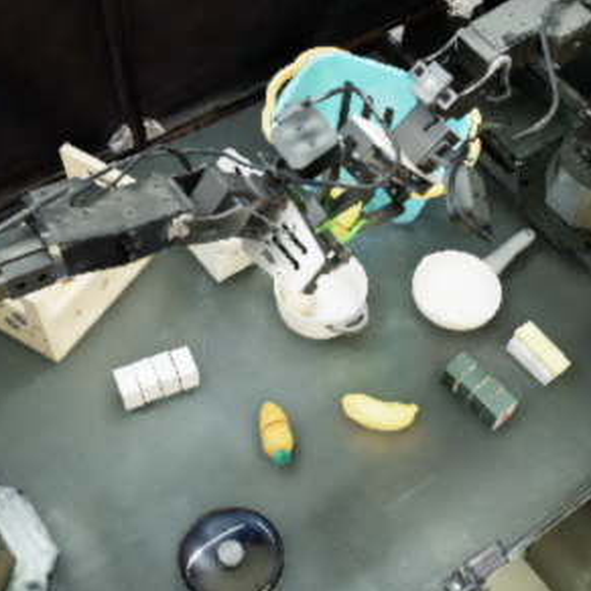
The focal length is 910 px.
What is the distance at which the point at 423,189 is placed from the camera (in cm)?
92.5

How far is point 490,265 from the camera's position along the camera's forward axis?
119.8 centimetres

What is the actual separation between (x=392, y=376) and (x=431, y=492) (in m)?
0.159

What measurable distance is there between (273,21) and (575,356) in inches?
24.66

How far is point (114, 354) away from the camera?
1137 mm

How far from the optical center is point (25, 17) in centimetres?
107.8

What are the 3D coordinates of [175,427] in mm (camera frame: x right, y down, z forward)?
(-141, 157, 1082)

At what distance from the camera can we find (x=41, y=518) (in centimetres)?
101.6

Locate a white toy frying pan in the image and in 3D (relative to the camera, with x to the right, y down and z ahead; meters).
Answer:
(476, 287), at (0.241, -0.011, 1.203)

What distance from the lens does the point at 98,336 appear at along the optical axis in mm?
1151

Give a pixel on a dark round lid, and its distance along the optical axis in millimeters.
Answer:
(220, 563), 977 millimeters

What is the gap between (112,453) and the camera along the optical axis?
3.483 feet

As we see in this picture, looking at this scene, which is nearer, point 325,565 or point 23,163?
point 325,565

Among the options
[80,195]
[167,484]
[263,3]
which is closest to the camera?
[80,195]

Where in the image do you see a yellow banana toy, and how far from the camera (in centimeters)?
[401,413], 106.5 centimeters

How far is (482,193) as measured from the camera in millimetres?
835

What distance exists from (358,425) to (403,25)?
0.699m

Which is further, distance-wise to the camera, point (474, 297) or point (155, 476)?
point (474, 297)

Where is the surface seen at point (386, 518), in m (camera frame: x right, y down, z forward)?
(0.105, 0.256, 1.022)

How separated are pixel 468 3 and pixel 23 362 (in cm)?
90.2

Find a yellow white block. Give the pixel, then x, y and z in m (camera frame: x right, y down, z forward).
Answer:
(541, 342), at (0.309, 0.058, 1.124)
